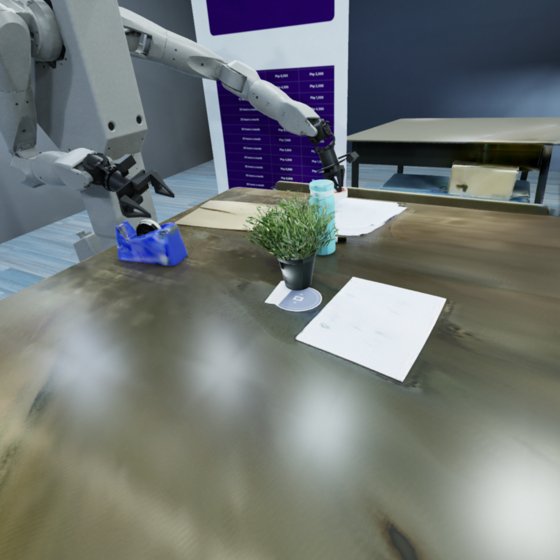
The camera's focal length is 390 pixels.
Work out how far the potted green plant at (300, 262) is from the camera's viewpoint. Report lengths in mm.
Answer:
around 871mm
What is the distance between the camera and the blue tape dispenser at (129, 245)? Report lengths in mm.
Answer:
around 1115mm
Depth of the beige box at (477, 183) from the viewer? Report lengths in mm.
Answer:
around 2181mm
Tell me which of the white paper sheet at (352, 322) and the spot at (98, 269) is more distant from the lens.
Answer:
the spot at (98, 269)
